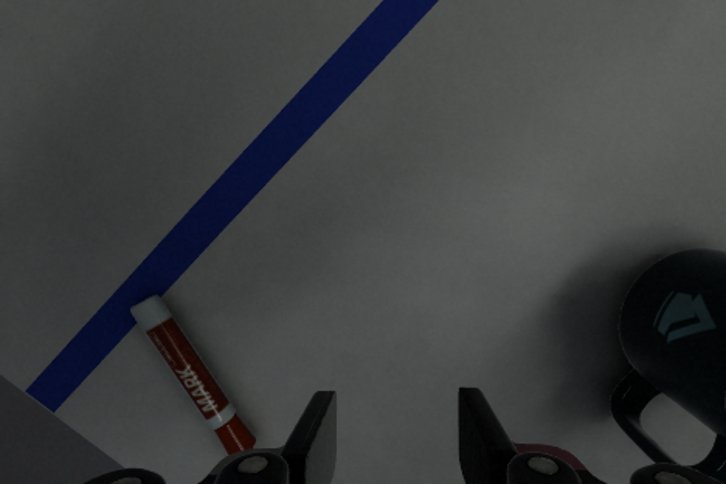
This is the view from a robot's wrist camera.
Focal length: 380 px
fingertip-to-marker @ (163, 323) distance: 18.1 cm
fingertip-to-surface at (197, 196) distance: 18.7 cm
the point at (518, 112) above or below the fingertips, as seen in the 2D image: above
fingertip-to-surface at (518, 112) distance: 19.0 cm
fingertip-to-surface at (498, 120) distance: 18.3 cm
